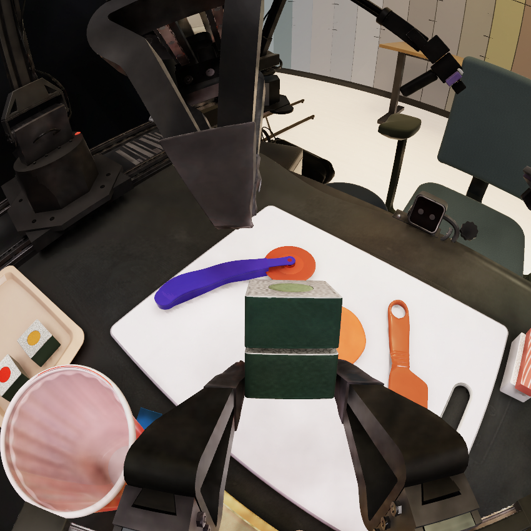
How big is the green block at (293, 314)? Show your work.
Actual span ≈ 3.6 cm
Opposite edges: (244, 313), (341, 315)
Apparent span = sqrt((341 - 244)^2 + (315 - 313)^2) = 97 px
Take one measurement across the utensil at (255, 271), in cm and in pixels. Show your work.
Actual span ≈ 18.1 cm
Opposite edges: (156, 292), (314, 259)
Apparent span = sqrt((314 - 156)^2 + (292 - 259)^2) = 161 px
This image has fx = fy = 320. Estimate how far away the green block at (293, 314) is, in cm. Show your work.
Depth = focal length * actual span / apparent span = 320 * 3.6 / 97 = 11.9 cm
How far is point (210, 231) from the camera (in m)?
0.418
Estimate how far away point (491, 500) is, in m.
0.168
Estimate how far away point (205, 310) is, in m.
0.321
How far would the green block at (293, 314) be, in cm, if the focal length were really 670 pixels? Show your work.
Depth = focal length * actual span / apparent span = 670 * 3.6 / 97 = 24.9 cm
